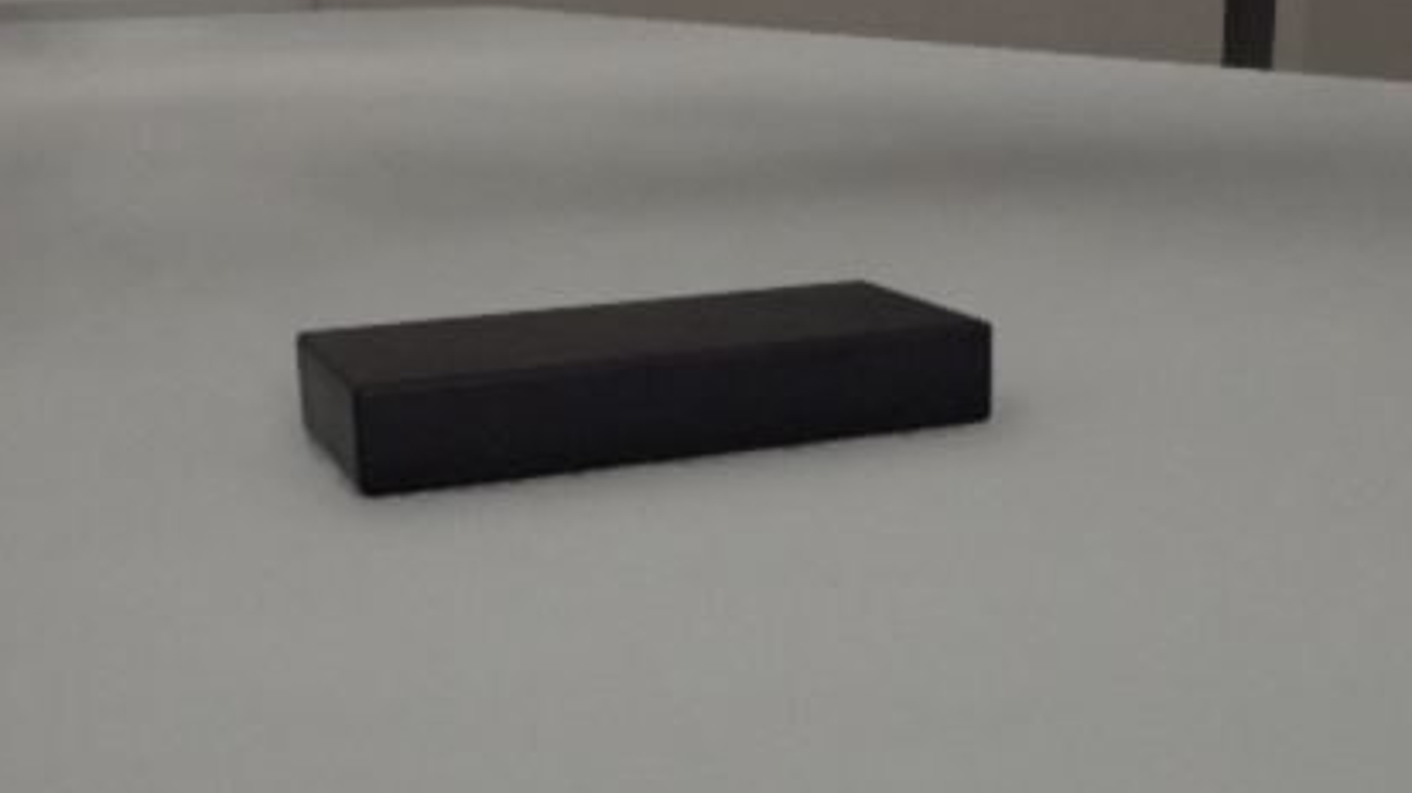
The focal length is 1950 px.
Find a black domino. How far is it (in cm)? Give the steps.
Location: (856, 340)
Opposite edges: (301, 418), (990, 353)
Span in the image = sqrt((990 - 301)^2 + (418 - 353)^2) = 692 px
Real span: about 4.6 cm
Depth = focal length * real span / span in the image = 1950 * 4.6 / 692 = 13.0 cm
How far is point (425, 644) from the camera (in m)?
0.10
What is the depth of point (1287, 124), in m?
0.34
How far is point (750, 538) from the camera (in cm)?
11.1
